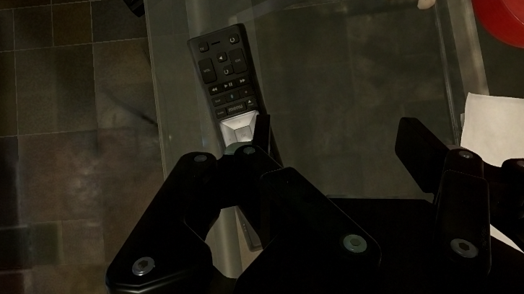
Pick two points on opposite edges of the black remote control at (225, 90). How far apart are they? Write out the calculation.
Actual span ≈ 4.8 cm
Endpoints: (204, 97), (258, 81)
Span in pixels = sqrt((258 - 204)^2 + (97 - 81)^2) = 56 px
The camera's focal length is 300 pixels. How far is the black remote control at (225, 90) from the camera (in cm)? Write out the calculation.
Distance = focal length * actual span / span in pixels = 300 * 4.8 / 56 = 25.7 cm
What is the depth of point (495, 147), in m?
0.251
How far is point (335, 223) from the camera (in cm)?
7.6
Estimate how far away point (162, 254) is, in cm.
7.2
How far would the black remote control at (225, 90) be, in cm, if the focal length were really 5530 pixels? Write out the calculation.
Distance = focal length * actual span / span in pixels = 5530 * 4.8 / 56 = 474.0 cm
